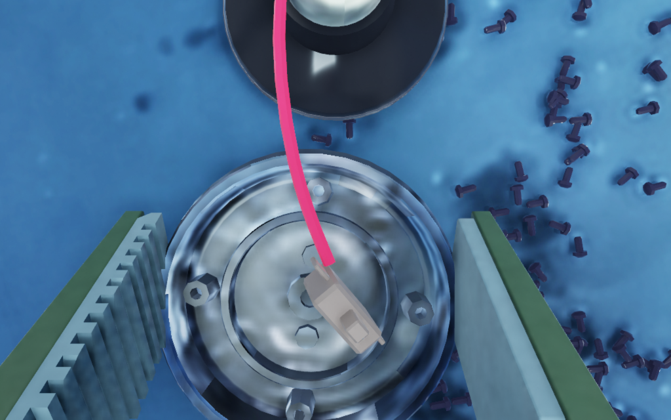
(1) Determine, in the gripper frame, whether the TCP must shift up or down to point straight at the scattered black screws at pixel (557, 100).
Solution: Up.
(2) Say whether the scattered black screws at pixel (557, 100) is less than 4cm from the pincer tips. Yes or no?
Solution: No.
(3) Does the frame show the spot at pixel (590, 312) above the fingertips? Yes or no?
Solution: No.
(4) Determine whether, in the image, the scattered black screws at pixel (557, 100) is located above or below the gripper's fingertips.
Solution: Above.
